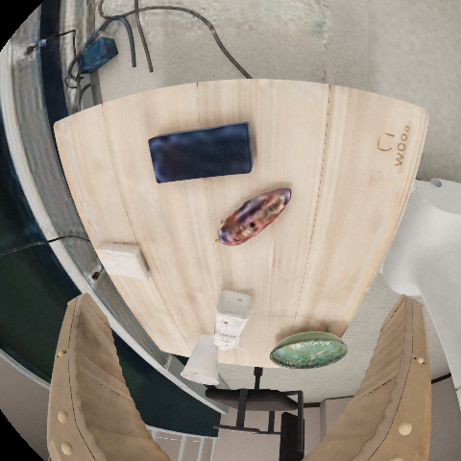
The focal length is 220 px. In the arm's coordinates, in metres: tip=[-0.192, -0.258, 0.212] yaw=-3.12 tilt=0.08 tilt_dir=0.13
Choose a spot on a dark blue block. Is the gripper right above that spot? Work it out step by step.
Dark blue block: pixel (213, 151)
Going straight down, the gripper lands at: (266, 166)
Gap right in the image ≈ -0.057 m
Gap up in the image ≈ 0.027 m
Image right, in the arm's axes = (cos(yaw), sin(yaw)) = (cos(-3.12), sin(-3.12)) = (-1.000, -0.022)
Image up, in the arm's axes = (-sin(yaw), cos(yaw)) = (0.022, -1.000)
Move = gap right · image right + gap up · image up = -0.057 · (-1.000, -0.022) + 0.027 · (0.022, -1.000) = (0.058, -0.026) m
Goal = tip + move = (-0.192, -0.258) + (0.058, -0.026) = (-0.134, -0.284) m
Distance to move = √(0.058² + (-0.026)²) = 0.064 m
Lined up (within 0.02 m)? 0.064 ≥ 0.02, so no
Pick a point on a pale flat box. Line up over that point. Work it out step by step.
Pale flat box: pixel (133, 262)
Going straight down, the gripper lands at: (266, 166)
Gap right in the image ≈ -0.247 m
Gap up in the image ≈ -0.173 m
Image right, in the arm's axes = (cos(yaw), sin(yaw)) = (cos(-3.12), sin(-3.12)) = (-1.000, -0.022)
Image up, in the arm's axes = (-sin(yaw), cos(yaw)) = (0.022, -1.000)
Move = gap right · image right + gap up · image up = -0.247 · (-1.000, -0.022) + (-0.173) · (0.022, -1.000) = (0.243, 0.178) m
Goal = tip + move = (-0.192, -0.258) + (0.243, 0.178) = (0.051, -0.080) m
Distance to move = √(0.243² + 0.178²) = 0.301 m
Lined up before moving (within 0.02 m)? 0.301 ≥ 0.02, so no
